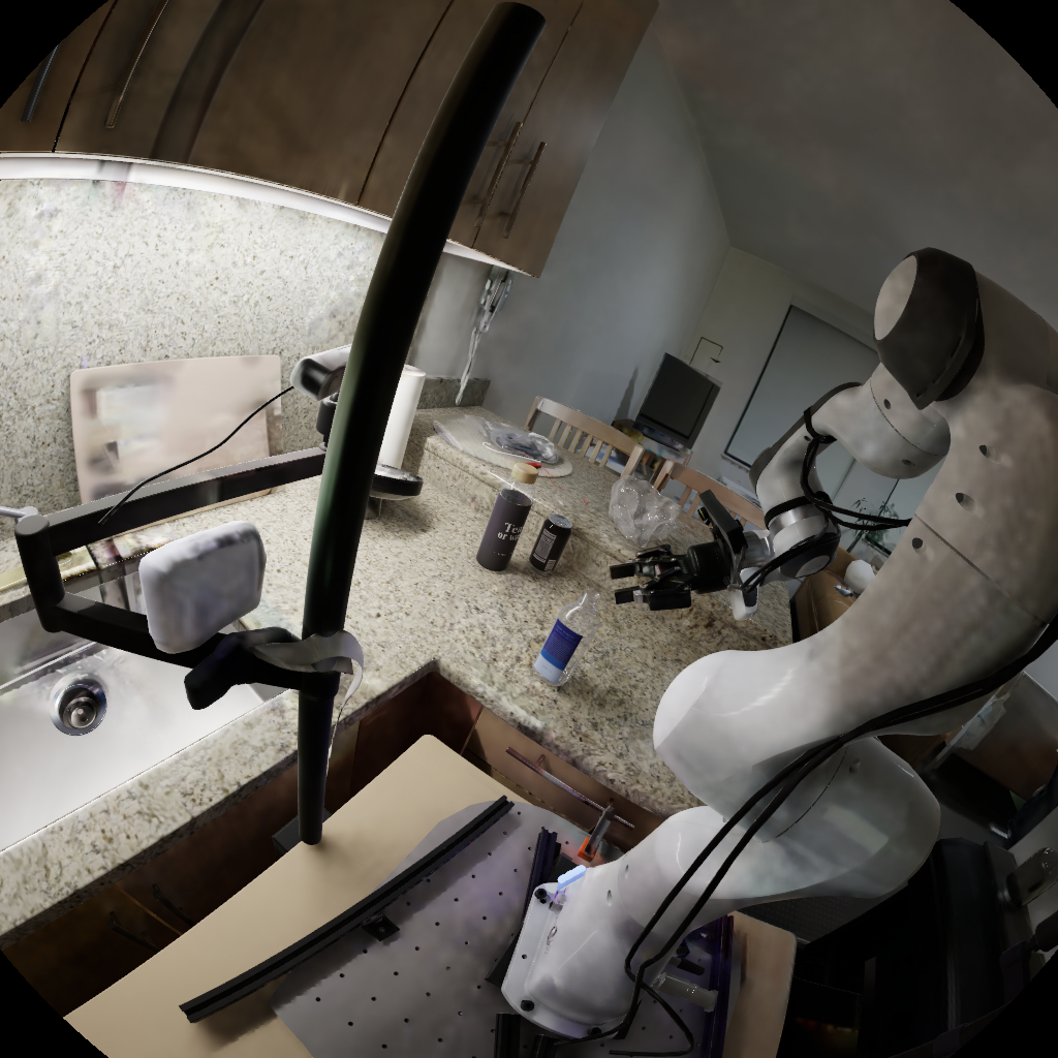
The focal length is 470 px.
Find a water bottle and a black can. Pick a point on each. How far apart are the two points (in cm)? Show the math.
Water bottle: at (579, 618), depth ≈ 67.9 cm
Black can: at (550, 548), depth ≈ 100.1 cm
Gap in the image plane ≈ 9.6 cm
Depth gap = 100.1 - 67.9 = 32.2 cm
Distance = sqrt(gap in the image plane^2 + depth gap^2) = sqrt(9.6^2 + 32.2^2) = 33.6 cm
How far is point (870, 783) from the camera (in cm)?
20.8
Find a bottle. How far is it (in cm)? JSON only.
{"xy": [512, 524], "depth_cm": 91.8}
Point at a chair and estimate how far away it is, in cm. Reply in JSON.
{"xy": [564, 411], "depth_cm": 173.1}
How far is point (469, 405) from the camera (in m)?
1.604
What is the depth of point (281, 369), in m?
0.878
